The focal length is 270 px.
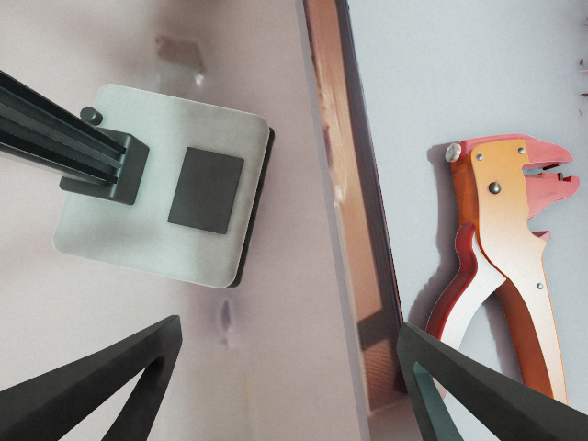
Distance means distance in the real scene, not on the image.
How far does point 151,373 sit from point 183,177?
0.639 metres

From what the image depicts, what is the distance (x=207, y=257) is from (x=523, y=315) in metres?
0.610

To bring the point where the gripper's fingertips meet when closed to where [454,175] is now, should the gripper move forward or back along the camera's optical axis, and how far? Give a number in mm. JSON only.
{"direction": "forward", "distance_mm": 67}

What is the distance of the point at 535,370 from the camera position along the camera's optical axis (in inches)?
6.12

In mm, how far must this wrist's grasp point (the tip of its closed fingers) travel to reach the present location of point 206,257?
588

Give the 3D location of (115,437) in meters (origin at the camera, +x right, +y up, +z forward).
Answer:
(-0.053, -0.065, 0.079)

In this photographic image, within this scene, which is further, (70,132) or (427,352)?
(70,132)

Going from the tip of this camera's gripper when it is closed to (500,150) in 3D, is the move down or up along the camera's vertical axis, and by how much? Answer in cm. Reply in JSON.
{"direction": "up", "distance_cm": 8.8}

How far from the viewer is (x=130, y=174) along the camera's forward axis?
2.054 feet

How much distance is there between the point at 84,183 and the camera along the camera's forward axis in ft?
1.923

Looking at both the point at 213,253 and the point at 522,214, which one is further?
the point at 213,253

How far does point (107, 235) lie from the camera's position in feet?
2.163

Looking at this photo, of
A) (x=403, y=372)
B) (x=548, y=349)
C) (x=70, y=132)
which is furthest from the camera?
(x=70, y=132)

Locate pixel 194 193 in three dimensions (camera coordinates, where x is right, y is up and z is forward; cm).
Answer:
(-24.9, 6.8, 66.5)

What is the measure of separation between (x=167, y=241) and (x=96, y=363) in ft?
2.126

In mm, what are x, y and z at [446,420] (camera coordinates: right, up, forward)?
(49, -64, 85)

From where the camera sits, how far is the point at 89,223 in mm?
662

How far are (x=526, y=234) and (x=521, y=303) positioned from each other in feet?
0.131

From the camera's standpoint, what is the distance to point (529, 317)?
15.1cm

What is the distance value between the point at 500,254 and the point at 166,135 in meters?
0.735

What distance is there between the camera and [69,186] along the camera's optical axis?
1.920 ft

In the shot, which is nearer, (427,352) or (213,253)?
(427,352)

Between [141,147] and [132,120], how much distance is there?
0.107 meters

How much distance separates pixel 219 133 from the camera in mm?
688

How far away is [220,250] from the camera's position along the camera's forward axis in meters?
0.658

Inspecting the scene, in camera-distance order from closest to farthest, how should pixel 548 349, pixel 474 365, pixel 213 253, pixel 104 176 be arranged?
1. pixel 474 365
2. pixel 548 349
3. pixel 104 176
4. pixel 213 253

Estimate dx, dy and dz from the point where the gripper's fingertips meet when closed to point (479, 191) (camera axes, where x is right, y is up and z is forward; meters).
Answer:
(0.111, 0.063, 0.048)
